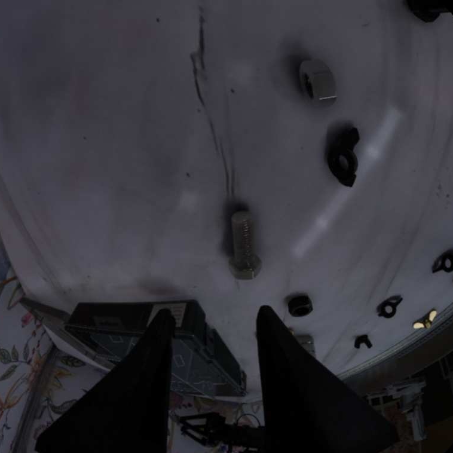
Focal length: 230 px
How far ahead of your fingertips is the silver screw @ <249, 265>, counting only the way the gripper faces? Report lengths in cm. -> Roughly 6.5 cm.
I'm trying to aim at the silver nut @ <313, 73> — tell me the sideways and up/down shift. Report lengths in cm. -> Right by 4.5 cm, up by 10.9 cm.
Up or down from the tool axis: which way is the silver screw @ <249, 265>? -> Down.
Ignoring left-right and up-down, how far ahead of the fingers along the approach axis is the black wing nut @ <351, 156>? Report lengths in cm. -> Roughly 4.7 cm.
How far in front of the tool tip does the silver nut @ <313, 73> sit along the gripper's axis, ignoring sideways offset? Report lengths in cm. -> Roughly 4.1 cm.
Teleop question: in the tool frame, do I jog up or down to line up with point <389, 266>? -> Down.
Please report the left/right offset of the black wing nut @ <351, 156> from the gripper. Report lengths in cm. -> Right by 7.7 cm.
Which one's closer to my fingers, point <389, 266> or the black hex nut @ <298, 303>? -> The black hex nut @ <298, 303>.
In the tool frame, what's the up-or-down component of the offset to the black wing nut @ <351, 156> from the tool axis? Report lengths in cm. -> Up by 6.9 cm.
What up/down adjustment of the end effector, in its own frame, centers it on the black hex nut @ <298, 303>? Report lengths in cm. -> Down by 8.0 cm.
